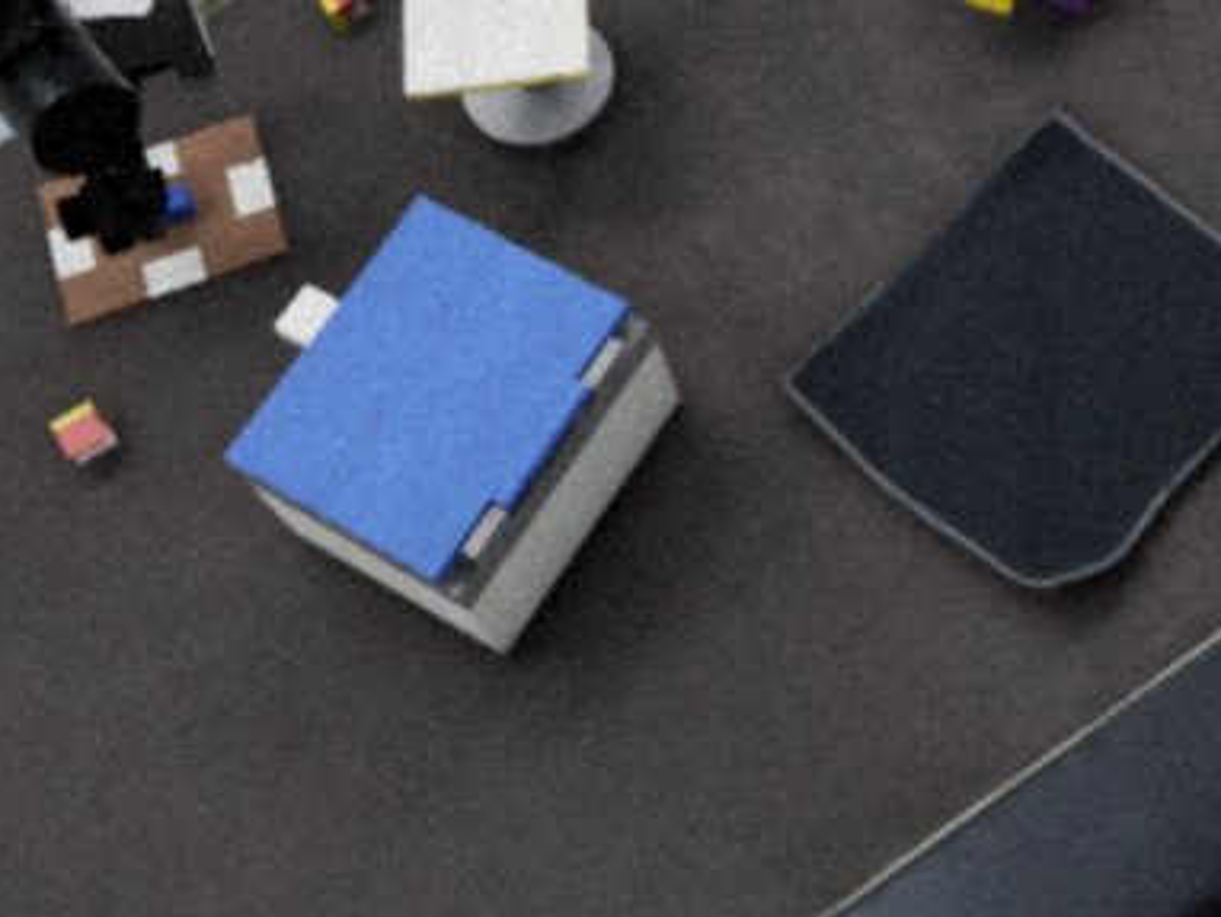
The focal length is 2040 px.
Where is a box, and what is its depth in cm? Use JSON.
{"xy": [429, 381], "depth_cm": 107.9}
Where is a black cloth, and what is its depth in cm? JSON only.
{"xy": [1107, 375], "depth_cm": 115.9}
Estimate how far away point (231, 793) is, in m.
1.126
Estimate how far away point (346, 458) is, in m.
1.068
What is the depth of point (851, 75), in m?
1.252
